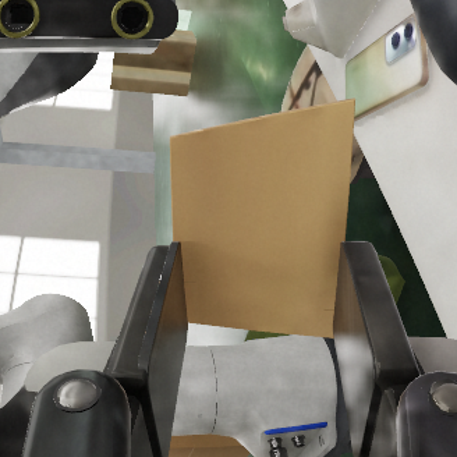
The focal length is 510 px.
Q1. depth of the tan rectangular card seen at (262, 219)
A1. 0.092 meters.

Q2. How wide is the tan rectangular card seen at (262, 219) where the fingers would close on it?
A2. 0.032 meters.

